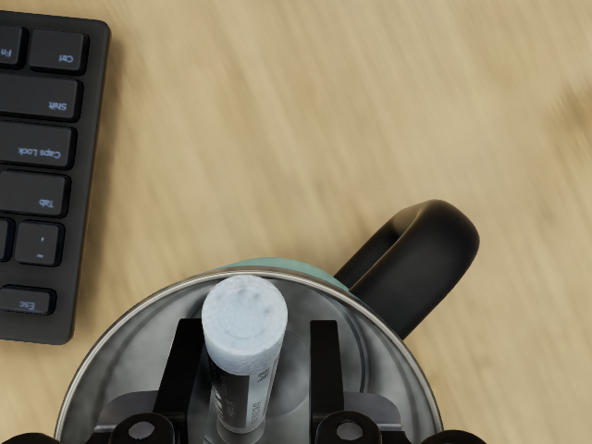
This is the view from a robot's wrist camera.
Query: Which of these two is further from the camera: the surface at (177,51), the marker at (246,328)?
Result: The surface at (177,51).
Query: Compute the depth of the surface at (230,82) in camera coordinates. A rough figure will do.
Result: 25cm.
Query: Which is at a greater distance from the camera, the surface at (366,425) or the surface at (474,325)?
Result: The surface at (474,325).
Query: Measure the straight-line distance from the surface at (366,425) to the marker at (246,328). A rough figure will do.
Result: 3cm.
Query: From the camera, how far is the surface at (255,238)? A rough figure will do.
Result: 25cm.
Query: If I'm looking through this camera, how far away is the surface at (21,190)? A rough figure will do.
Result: 23cm.
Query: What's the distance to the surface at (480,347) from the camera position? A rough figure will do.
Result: 25cm.
